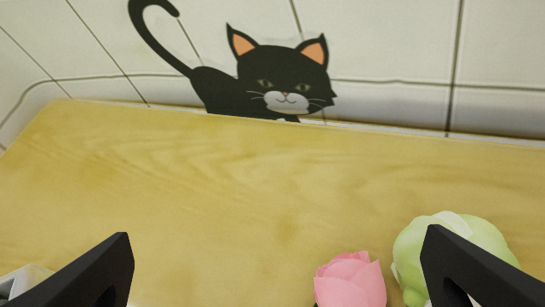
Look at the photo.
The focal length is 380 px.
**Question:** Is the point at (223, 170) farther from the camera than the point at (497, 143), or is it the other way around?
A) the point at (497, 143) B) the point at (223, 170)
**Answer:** B

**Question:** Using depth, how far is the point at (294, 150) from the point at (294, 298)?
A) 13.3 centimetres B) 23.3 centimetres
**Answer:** A

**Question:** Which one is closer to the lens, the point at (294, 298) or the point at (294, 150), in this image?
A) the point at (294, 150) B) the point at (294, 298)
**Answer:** B

